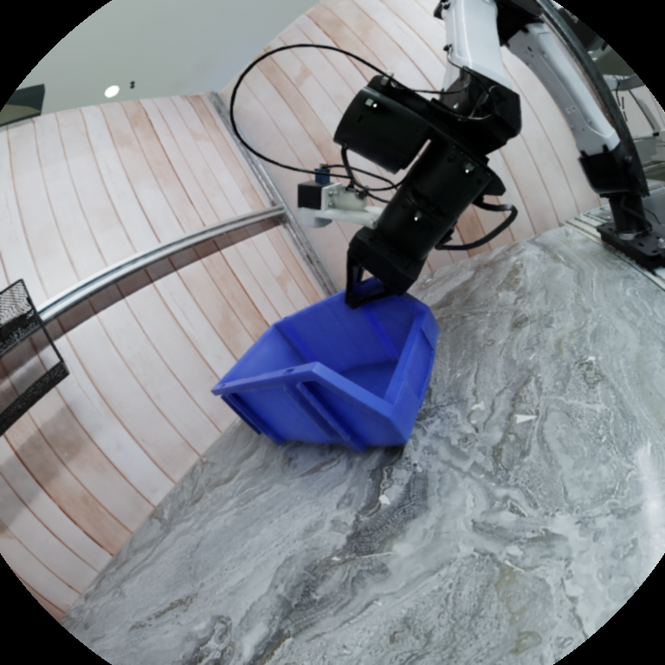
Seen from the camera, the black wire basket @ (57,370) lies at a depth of 224 mm.
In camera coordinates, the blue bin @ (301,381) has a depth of 208 mm.
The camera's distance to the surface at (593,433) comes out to 123 mm.
